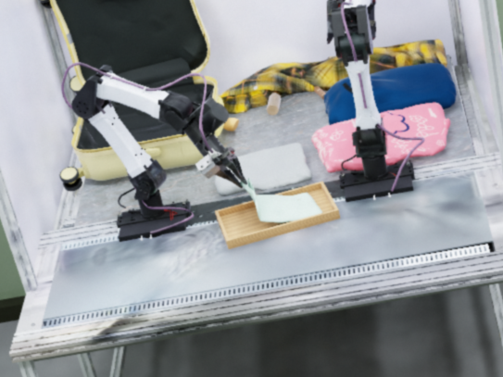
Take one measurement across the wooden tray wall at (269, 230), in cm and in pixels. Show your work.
Real size ≈ 29.2 cm
Endpoints: (229, 242), (338, 212)
Size in pixels = √((338 − 229)² + (242 − 212)²) = 113 px
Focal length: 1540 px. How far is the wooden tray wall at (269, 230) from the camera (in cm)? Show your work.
Distance from the camera = focal length × real size ÷ size in pixels = 1540 × 29.2 ÷ 113 = 397.9 cm
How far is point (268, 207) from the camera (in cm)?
399.8
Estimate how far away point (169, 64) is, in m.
4.651
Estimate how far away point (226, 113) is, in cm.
390.5
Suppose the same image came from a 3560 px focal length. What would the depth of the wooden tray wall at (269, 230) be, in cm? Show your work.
Distance from the camera = focal length × real size ÷ size in pixels = 3560 × 29.2 ÷ 113 = 919.9 cm
